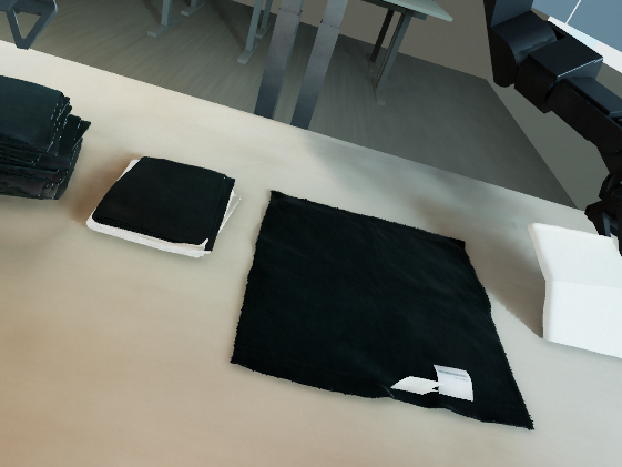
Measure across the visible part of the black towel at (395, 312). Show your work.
Real span ≈ 31.2 cm
Edge pixels: (247, 277), (499, 337)
Apparent span = √((499 - 247)² + (337 - 277)²) = 259 px
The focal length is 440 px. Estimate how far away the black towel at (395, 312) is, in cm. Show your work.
Distance = focal length · real span / apparent span = 440 · 31.2 / 259 = 53.0 cm
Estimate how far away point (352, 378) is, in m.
0.432
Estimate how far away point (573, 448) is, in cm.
43.8
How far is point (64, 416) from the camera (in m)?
0.339
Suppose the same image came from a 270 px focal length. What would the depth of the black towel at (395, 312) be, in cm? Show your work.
Distance = focal length · real span / apparent span = 270 · 31.2 / 259 = 32.5 cm
